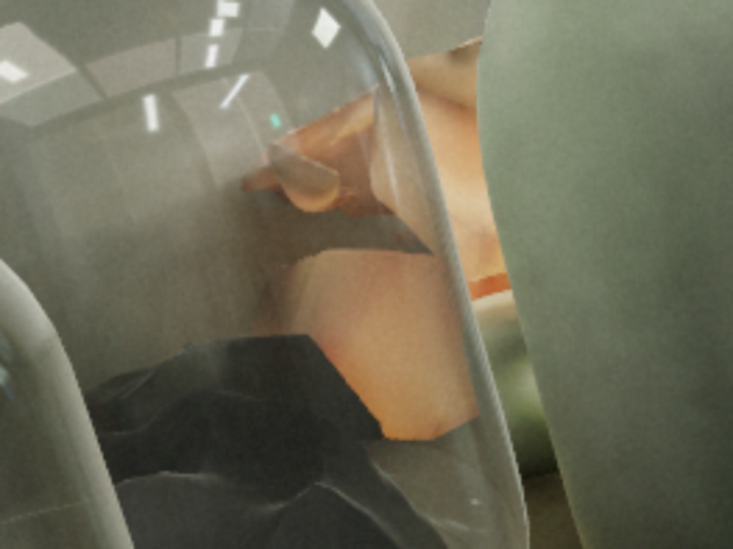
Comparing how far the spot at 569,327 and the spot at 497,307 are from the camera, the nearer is the spot at 569,327.
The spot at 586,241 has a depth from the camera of 19.6 cm.
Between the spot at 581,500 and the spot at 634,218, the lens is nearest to the spot at 634,218.
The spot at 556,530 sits 26.6 cm from the camera.
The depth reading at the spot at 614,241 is 18.9 cm.
